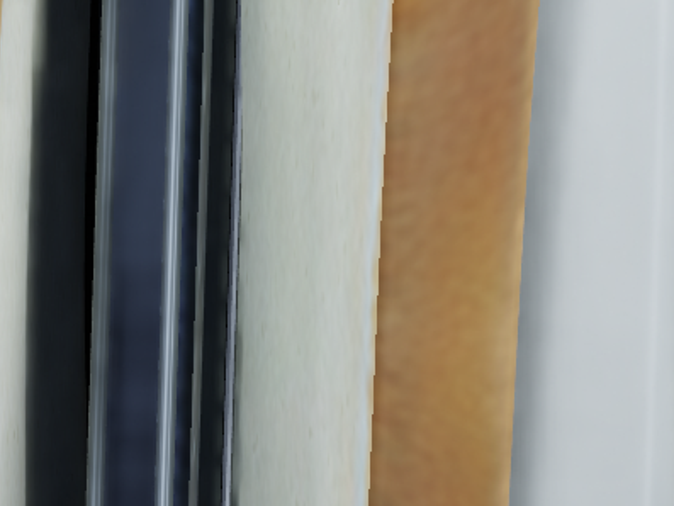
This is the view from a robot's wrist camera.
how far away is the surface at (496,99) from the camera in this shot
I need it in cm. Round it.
approx. 18 centimeters
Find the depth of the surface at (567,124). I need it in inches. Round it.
approx. 8 inches
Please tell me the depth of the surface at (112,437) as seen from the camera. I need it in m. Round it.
approx. 0.22 meters
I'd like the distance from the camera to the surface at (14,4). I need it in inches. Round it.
approx. 8 inches
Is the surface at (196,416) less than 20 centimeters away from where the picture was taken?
no
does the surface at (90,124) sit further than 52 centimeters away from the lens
no
